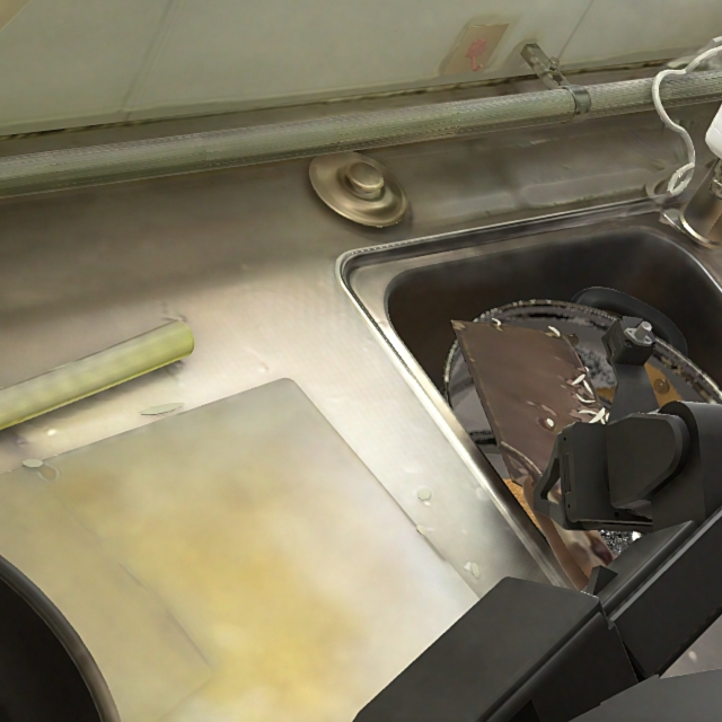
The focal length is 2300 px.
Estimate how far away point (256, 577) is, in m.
1.493
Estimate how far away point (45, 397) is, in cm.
149.6
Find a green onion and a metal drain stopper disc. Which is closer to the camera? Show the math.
Green onion: pixel (144, 358), depth ≈ 155.9 cm
Metal drain stopper disc: pixel (369, 205), depth ≈ 179.9 cm
Compare the depths: 155.9 < 179.9
Closer: green onion
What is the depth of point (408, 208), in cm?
183.9
